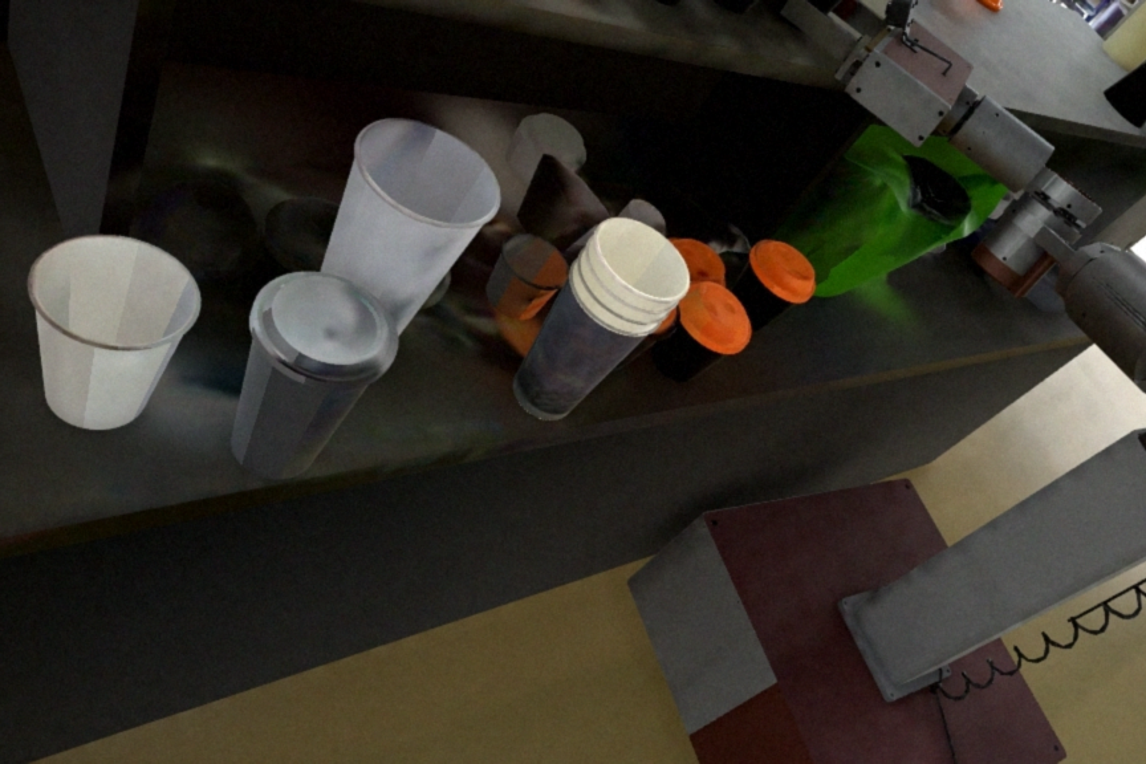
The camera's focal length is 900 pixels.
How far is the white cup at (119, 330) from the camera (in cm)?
61.9
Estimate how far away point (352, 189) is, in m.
0.59
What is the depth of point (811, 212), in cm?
115.4
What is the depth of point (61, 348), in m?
0.54
